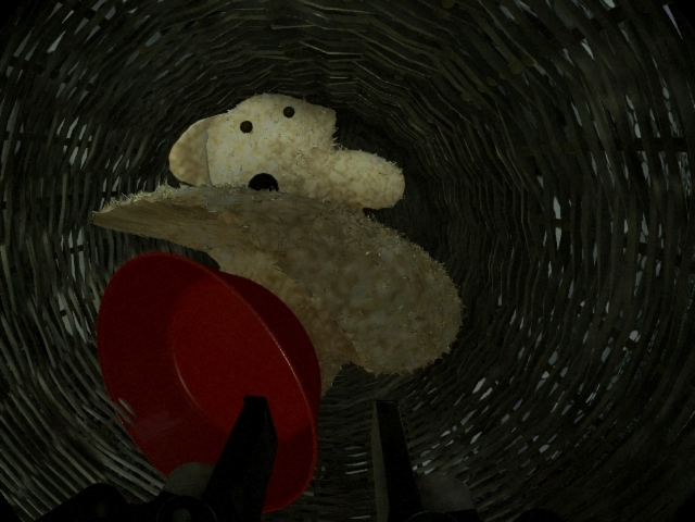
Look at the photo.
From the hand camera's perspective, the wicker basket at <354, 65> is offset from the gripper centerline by 4.8 in up.
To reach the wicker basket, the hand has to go right.
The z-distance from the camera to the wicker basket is 4.0 in.
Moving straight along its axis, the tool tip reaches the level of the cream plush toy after 0.5 in.
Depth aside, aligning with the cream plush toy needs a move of 0.2 in left and 2.4 in up.
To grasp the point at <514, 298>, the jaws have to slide right.
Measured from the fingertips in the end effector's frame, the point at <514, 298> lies 3.2 in right, 0.9 in up and 1.5 in forward.
